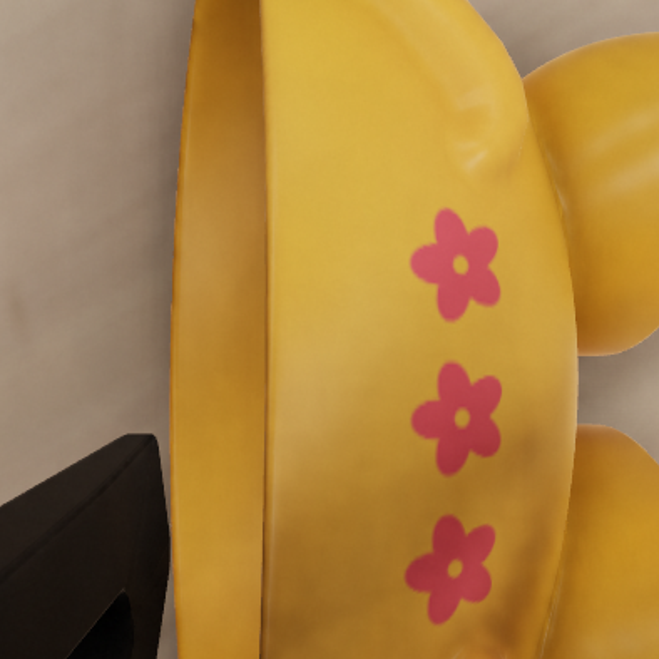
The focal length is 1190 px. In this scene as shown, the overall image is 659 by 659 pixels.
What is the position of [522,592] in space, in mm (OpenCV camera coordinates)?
(20, 27, 122)

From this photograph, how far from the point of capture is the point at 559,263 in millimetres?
126

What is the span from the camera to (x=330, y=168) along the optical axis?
10.8cm

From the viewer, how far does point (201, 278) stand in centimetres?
17.6

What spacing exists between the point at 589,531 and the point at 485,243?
4.2cm

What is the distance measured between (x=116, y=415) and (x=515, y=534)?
81 mm

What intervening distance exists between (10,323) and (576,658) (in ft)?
0.322

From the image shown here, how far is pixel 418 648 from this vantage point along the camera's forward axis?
0.114m

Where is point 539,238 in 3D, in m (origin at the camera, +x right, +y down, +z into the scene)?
(0.022, -0.009, 0.122)

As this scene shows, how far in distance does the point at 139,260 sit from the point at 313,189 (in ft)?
0.260

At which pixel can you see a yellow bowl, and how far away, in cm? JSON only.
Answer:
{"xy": [352, 532], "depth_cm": 10.8}

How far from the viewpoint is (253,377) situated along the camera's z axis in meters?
0.178

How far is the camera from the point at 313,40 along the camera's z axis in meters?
0.111

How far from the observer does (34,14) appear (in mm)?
183

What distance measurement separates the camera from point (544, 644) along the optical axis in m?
0.133
